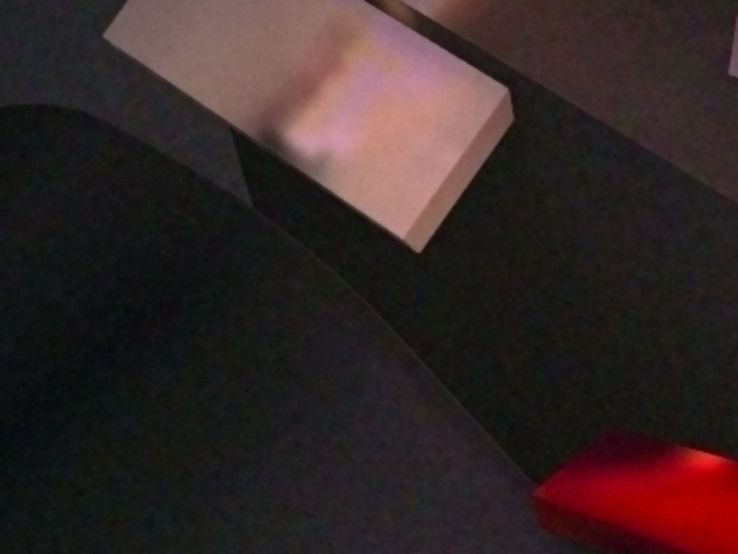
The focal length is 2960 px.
[request] how far away is the rectangular block at <354, 107> from the camera in this shot
A) 0.89 meters
B) 3.45 meters
C) 1.75 meters
[reply] A
[request] What's the camera's distance to the surface at <274, 117>?
A) 0.43 meters
B) 0.90 meters
[reply] B
[request] Estimate how far from the lens the surface at <469, 92> is.
A) 0.55 meters
B) 2.26 meters
C) 1.41 meters
D) 0.88 meters
[reply] D
[request] How far from the camera would you say the surface at <366, 28> is?
A) 0.23 meters
B) 0.90 meters
C) 0.12 meters
D) 0.46 meters
[reply] B
[request] How far from the rectangular block at <354, 107> is the surface at <437, 96>?
A) 0.03 meters
B) 0.01 meters
[reply] A
[request] The surface at <426, 103> from the surface at <274, 117>, distance?
A) 0.08 meters
B) 0.05 meters
[reply] B
[request] need distance the surface at <218, 103> to the surface at <352, 26>
A) 0.01 meters
B) 0.02 meters
C) 0.05 meters
D) 0.10 meters
[reply] C
